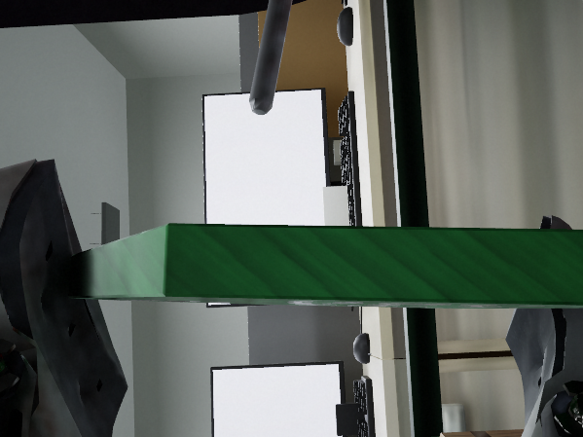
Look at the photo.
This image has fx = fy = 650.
> How far off is the point at 73,275 from whoever took this picture? Measure in metres. No need to be exact.
0.10
> How far off is the point at 422,336 from whoever took this picture? Measure in metres. No need to be exact.
1.00
> How far off is the point at 57,257 from whoever took this picture? Measure in metres. No need to be exact.
0.10
> How far off is the point at 315,38 from whoever took this picture? Measure in metres. No need to be exact.
1.95
